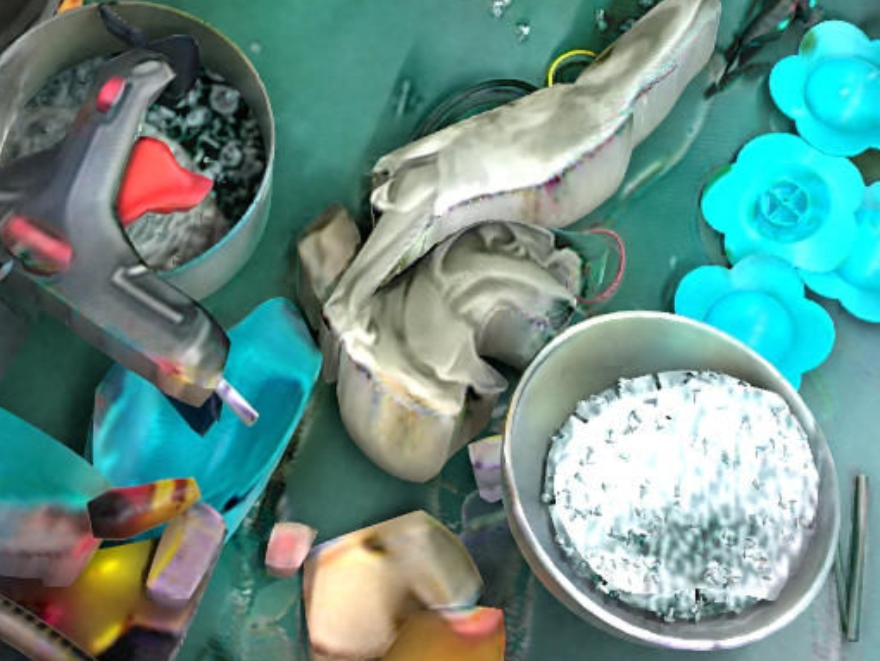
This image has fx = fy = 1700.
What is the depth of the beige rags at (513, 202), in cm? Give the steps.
True size ~ 11.1 cm
Endpoints: (429, 134), (603, 275)
Size in the image = sqrt((603 - 429)**2 + (275 - 134)**2) = 224 px
Depth = focal length * true size / size in the image = 1700 * 11.1 / 224 = 84.2 cm
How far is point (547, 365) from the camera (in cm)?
75.7
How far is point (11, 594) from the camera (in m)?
0.763
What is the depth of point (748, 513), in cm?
75.9
